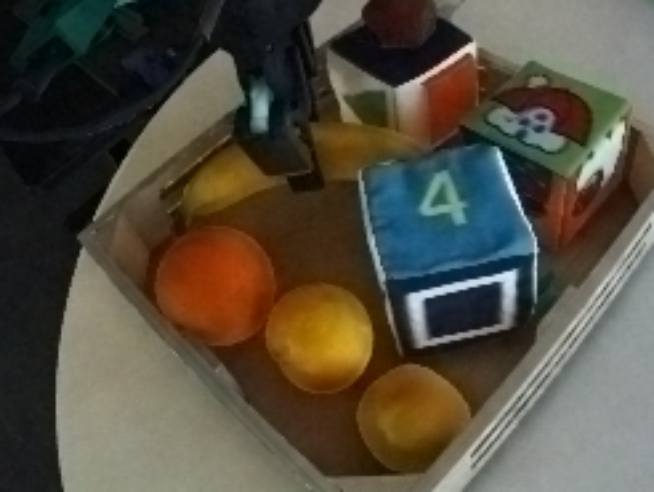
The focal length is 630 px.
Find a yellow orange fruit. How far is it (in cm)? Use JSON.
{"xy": [309, 341], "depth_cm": 31.2}
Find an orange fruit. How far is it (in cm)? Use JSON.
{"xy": [227, 267], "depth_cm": 33.0}
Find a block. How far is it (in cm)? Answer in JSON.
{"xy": [461, 272], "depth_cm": 29.9}
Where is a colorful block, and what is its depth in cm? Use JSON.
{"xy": [570, 163], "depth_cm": 33.3}
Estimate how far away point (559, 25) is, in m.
0.55
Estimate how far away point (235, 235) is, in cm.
35.0
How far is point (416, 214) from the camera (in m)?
0.32
